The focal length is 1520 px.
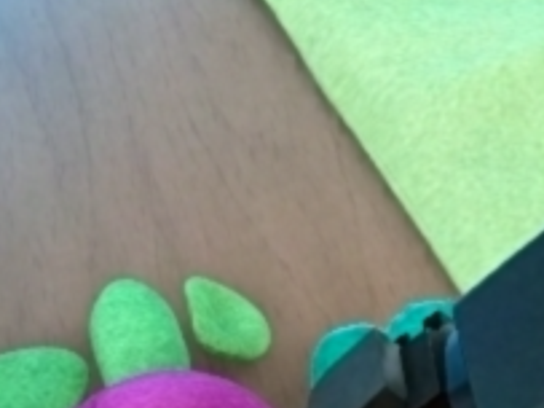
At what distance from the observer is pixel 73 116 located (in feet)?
1.556

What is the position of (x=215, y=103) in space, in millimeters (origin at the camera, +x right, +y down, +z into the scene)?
(-18, -31, 484)

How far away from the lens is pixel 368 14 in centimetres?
49.4

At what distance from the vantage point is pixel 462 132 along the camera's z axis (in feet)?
1.454

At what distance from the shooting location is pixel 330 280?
417mm

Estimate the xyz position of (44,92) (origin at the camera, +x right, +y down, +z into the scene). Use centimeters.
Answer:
(-7.1, -3.5, 48.4)

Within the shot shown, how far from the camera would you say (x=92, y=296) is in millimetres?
408

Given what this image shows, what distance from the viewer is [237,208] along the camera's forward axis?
44.1cm

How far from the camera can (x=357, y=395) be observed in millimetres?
216

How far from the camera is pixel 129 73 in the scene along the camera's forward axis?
0.495 metres

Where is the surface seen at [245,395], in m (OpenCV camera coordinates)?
(-0.006, 0.041, 0.321)

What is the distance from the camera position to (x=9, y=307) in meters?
0.403
